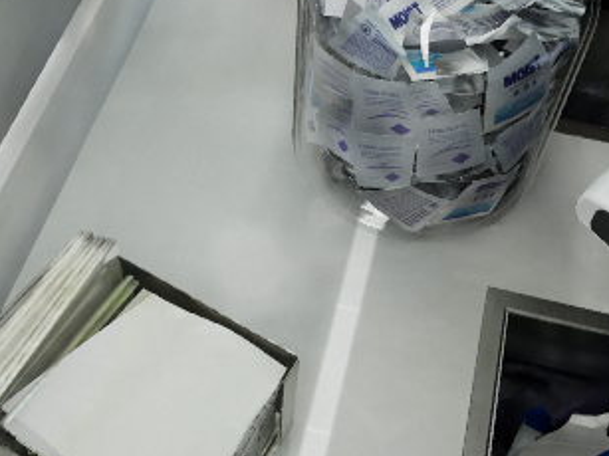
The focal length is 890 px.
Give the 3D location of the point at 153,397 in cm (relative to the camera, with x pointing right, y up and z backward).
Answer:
(-9.0, -10.2, -53.6)

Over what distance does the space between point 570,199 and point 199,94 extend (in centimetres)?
34.5

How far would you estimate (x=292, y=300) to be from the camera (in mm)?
702

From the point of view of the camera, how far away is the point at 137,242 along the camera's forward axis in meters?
0.727

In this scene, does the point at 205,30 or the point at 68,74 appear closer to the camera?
the point at 68,74

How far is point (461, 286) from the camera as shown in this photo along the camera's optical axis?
716 millimetres

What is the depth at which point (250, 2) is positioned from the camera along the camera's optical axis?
2.933ft

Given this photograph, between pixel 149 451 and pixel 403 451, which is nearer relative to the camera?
pixel 149 451

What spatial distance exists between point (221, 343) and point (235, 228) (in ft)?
0.643

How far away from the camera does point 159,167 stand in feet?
2.531

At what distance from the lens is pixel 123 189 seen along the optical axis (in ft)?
2.483

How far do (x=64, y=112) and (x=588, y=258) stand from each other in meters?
0.444

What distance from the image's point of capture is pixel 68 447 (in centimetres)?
51.8

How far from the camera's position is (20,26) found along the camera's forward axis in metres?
0.638

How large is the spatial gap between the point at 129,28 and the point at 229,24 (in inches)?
3.88

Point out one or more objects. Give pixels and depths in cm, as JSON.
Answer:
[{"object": "flat rectangular sheet", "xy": [564, 445], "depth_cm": 65.8}, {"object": "napkin", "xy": [167, 363], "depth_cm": 54.8}, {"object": "napkins", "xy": [52, 330], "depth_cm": 54.6}]

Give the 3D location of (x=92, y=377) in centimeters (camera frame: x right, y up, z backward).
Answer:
(-12.9, -9.1, -54.1)

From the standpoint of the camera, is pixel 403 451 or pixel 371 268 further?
pixel 371 268
